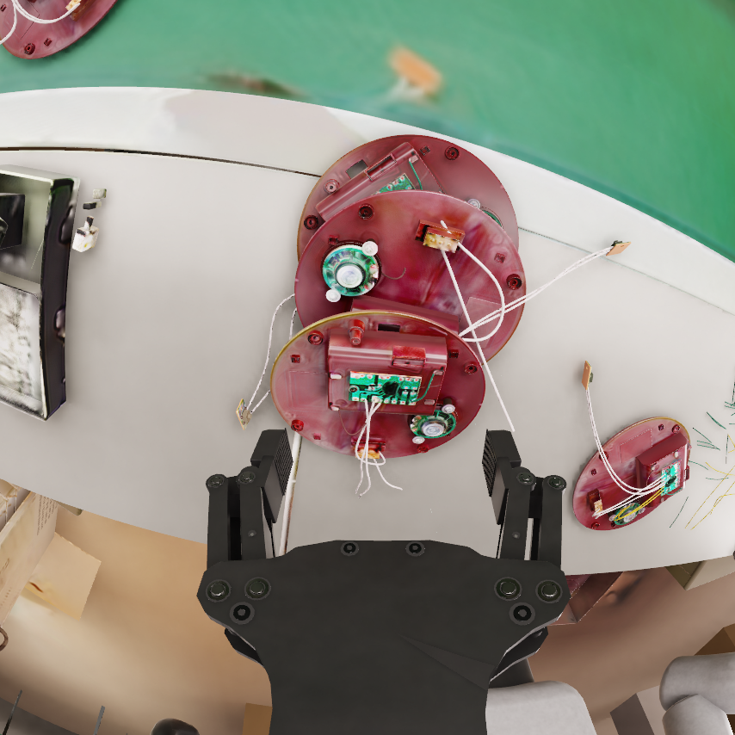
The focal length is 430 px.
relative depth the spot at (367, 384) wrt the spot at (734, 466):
-11.2 cm
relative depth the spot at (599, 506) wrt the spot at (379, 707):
24.2 cm
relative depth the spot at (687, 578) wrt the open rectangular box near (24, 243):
69.9 cm
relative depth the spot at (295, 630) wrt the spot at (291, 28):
-9.9 cm
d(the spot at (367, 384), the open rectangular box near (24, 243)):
24.5 cm
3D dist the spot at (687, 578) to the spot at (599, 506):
109.5 cm
